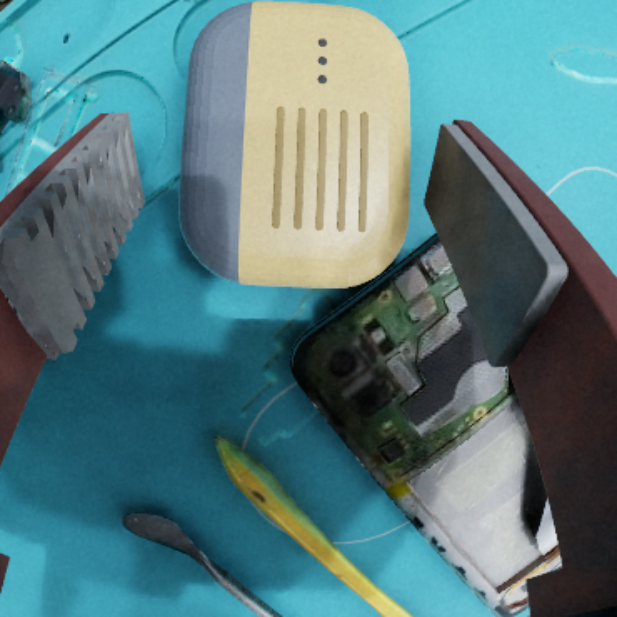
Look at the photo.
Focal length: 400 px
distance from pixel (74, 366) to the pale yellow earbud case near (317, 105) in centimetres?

Approximately 9.1 centimetres.

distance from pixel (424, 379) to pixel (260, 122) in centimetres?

Approximately 7.0 centimetres.

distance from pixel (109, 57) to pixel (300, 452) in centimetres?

Approximately 11.9 centimetres.

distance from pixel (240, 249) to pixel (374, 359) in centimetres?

Approximately 4.4 centimetres.

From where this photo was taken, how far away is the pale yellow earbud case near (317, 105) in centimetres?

Approximately 6.7 centimetres.

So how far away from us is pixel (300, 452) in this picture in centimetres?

Approximately 10.4 centimetres.

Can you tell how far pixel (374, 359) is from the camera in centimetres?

Approximately 9.6 centimetres.

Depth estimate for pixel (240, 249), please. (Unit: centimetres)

Approximately 7.2 centimetres.

